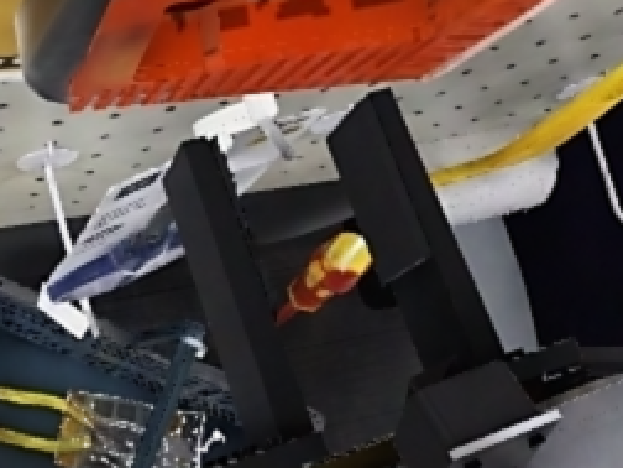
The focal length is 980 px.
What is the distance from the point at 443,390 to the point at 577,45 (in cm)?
40.7

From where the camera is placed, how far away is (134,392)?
2.913ft

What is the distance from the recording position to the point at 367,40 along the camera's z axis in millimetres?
177

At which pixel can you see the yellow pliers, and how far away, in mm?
(85,439), 844 mm

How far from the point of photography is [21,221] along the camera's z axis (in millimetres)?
628

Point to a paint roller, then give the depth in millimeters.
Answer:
[490,182], 466 millimeters

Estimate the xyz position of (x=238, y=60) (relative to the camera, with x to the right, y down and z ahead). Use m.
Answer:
(-0.013, -0.030, 0.173)

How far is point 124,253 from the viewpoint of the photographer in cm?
38.5

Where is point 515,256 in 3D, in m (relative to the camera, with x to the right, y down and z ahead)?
(0.383, 0.046, 1.926)

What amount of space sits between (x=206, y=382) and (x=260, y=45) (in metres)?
0.63

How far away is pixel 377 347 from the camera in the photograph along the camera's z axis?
1.00 meters

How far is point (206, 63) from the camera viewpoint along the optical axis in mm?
174

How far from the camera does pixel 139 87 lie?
0.17m

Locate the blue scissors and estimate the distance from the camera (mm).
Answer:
[129, 211], 325 mm

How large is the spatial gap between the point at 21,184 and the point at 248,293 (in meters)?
0.35

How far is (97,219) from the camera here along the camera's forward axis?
1.008 feet
